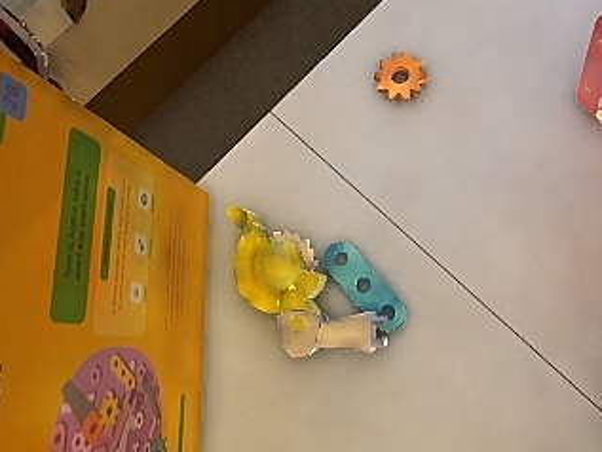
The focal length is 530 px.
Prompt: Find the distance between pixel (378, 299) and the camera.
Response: approximately 508 millimeters

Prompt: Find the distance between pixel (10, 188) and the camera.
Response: approximately 323 millimeters

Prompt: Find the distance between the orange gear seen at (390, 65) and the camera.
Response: approximately 558 millimeters

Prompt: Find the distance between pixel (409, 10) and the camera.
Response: approximately 579 millimeters

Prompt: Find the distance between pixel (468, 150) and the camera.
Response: approximately 529 millimeters

